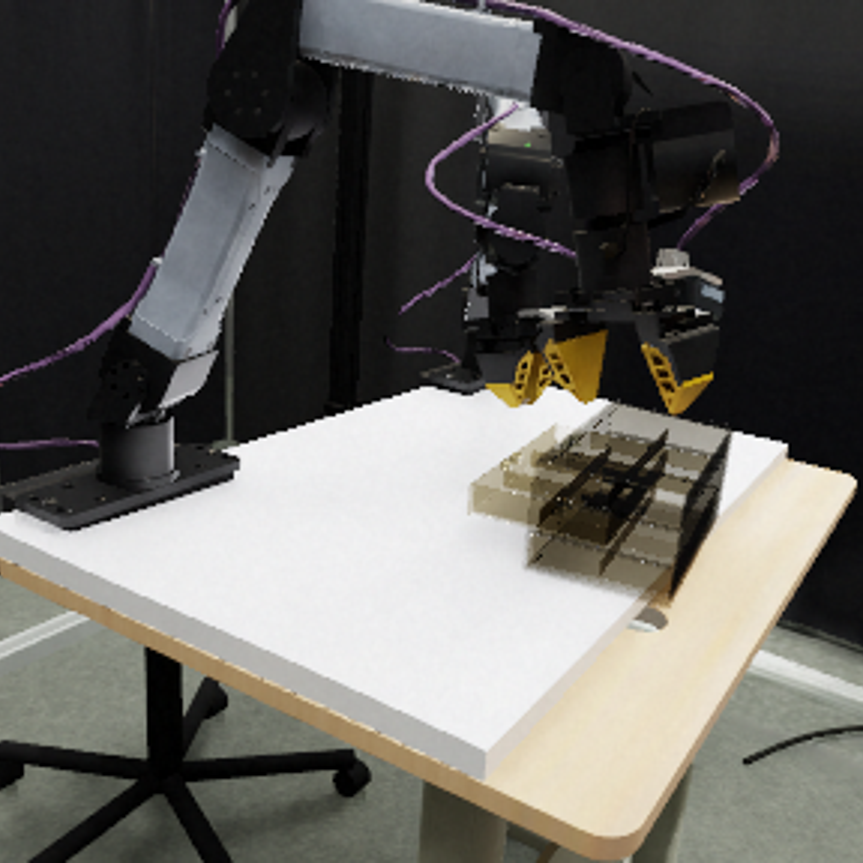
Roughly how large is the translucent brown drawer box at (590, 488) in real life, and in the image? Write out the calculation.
Actual size: about 22.2 cm
Opposite edges: (495, 465), (716, 520)
Apparent size = sqrt((716 - 495)^2 + (520 - 465)^2) = 228 px
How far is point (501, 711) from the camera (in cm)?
59.0
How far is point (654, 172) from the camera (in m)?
0.66
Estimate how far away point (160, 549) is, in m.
0.75
